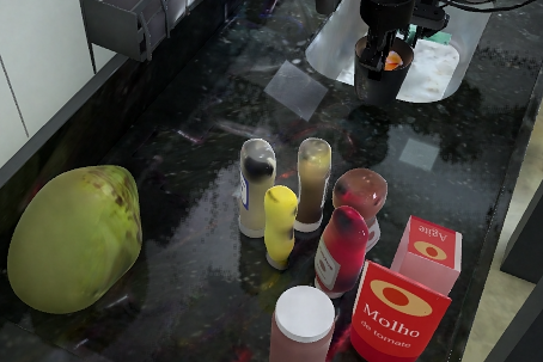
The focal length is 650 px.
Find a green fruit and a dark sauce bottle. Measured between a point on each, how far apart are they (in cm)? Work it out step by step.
Green fruit: at (79, 237), depth ≈ 78.9 cm
Dark sauce bottle: at (313, 194), depth ≈ 88.7 cm
Difference across the image ≈ 30.1 cm
Depth difference = 88.7 - 78.9 = 9.8 cm
Distance = sqrt(difference across the image^2 + depth difference^2) = sqrt(30.1^2 + 9.8^2) = 31.7 cm
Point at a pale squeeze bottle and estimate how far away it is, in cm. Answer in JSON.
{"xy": [252, 154], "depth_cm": 84.1}
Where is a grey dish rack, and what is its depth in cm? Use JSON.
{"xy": [111, 19], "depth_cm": 87.7}
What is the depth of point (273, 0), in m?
1.334
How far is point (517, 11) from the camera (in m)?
1.325
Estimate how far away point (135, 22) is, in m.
0.859
